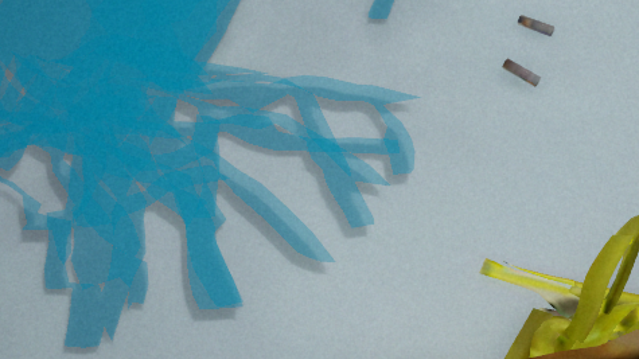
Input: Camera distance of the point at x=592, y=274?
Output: about 326 mm
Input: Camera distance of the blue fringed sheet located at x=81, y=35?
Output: about 487 mm
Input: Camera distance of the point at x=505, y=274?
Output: about 375 mm
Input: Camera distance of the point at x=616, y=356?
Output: about 254 mm
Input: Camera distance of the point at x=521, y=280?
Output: about 373 mm
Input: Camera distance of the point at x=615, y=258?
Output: about 323 mm
